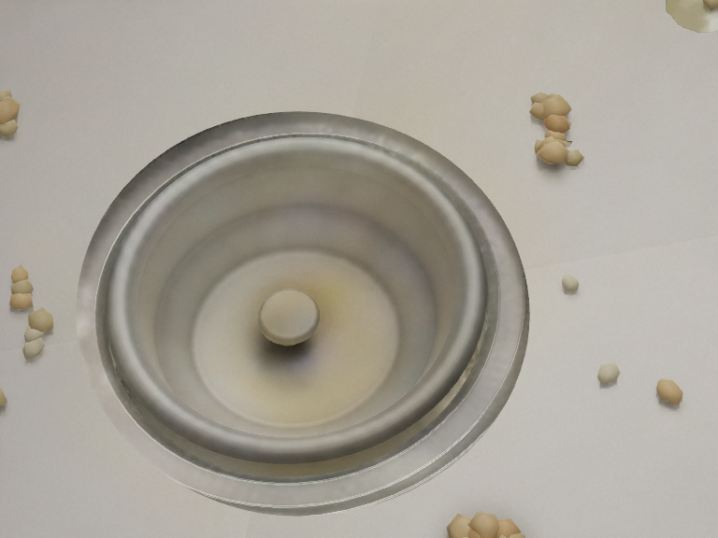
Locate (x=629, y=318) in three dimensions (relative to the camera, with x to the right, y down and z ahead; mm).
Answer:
(55, 10, 584)

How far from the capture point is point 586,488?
1.853 feet

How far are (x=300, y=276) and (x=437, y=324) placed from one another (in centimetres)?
3.4

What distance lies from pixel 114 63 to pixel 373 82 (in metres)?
0.055

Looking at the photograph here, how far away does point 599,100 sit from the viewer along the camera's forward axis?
0.607 m

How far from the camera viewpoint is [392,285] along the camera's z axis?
2.013 feet

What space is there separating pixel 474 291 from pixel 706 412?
53mm

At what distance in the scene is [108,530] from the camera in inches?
22.05

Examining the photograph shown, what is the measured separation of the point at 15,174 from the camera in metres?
0.595

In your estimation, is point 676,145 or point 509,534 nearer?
point 509,534

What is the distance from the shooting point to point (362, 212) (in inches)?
24.16

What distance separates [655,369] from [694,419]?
13 mm

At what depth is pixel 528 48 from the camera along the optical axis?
0.613 m

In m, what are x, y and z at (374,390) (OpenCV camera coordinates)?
(0.003, 0.026, 0.603)

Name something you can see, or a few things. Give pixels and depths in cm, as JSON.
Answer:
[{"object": "drain strainer basket", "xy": [366, 288], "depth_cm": 61.5}]

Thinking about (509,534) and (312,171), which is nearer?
(509,534)

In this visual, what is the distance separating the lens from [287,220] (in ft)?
2.023

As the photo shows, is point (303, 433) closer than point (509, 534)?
No
